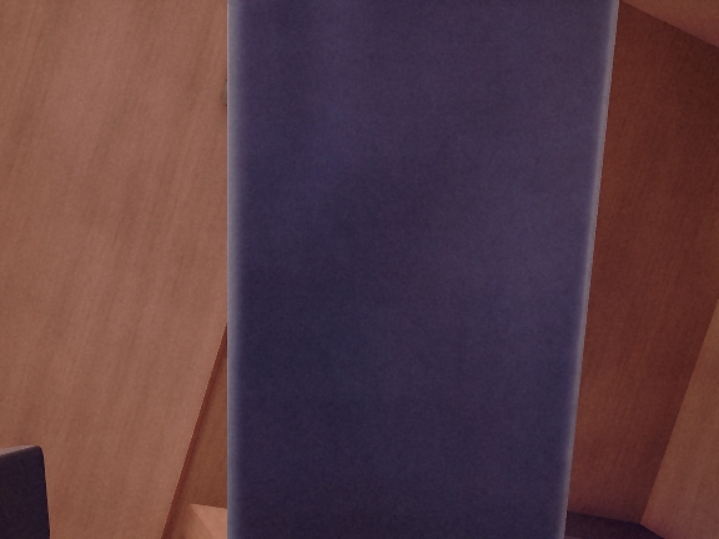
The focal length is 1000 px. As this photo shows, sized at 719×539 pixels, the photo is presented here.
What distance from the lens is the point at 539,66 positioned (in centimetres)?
8.9

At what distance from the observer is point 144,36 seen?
1.848 feet

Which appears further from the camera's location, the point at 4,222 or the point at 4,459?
the point at 4,222

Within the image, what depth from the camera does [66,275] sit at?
1.873 ft

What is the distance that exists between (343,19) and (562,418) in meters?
0.04

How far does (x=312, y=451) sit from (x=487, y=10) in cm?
4.5

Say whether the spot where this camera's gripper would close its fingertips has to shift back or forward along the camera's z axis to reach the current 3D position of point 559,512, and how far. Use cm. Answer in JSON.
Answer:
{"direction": "back", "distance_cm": 2.8}

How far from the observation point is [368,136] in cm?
9.0

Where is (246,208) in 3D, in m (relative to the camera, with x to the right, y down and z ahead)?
(-0.010, -0.006, 0.091)

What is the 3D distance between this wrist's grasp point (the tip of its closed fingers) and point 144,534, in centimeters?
50.5

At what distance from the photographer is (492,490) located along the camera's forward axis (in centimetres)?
10.0

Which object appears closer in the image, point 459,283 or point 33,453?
point 459,283

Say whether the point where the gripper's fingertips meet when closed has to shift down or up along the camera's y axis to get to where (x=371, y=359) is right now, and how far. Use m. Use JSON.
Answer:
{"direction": "up", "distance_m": 0.020}

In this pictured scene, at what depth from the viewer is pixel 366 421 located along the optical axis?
9.7 centimetres

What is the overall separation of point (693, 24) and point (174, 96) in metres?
0.36

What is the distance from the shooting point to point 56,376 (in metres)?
0.58

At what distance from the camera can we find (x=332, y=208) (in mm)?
92

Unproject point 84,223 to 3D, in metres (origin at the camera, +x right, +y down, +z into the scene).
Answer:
(-0.158, -0.026, 0.569)

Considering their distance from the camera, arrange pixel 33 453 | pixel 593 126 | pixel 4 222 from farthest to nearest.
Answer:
pixel 4 222
pixel 33 453
pixel 593 126

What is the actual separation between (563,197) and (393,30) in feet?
0.07

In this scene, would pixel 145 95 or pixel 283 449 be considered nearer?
pixel 283 449

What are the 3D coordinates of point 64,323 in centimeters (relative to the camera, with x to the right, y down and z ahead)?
(-17.1, 3.2, 57.4)

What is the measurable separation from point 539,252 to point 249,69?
3.2 cm

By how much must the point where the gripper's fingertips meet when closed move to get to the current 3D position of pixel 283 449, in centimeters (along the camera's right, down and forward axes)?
(-1.2, -1.1, -3.1)

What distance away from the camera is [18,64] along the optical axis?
1.811 ft

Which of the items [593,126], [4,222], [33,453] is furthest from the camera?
[4,222]
